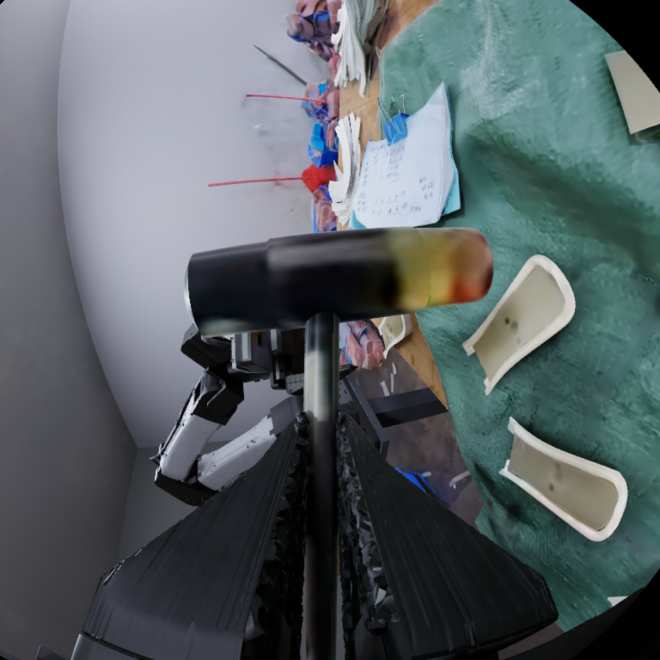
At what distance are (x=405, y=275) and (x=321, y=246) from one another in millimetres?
26

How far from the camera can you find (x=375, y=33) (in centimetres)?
31.9

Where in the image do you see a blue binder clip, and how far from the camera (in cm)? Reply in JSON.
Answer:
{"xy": [399, 120], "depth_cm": 29.8}

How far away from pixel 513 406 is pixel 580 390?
0.208ft

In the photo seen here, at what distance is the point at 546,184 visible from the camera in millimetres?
147

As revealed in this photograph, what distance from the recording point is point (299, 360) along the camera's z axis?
1.293ft

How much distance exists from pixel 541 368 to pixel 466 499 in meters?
1.540

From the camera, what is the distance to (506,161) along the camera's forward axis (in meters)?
0.172

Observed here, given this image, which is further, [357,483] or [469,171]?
[469,171]

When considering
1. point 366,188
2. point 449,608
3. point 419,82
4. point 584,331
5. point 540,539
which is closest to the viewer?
point 449,608

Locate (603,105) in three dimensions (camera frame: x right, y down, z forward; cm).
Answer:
(14.2, -11.7, 9.2)

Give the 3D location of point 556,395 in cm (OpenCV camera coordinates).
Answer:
(15.4, 4.5, 17.6)

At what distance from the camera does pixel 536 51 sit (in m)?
0.109

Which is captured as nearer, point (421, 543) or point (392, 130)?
point (421, 543)

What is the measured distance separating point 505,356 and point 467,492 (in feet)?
4.926

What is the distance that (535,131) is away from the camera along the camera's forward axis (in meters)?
0.129

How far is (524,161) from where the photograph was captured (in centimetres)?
15.1

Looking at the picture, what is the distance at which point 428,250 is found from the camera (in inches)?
3.68
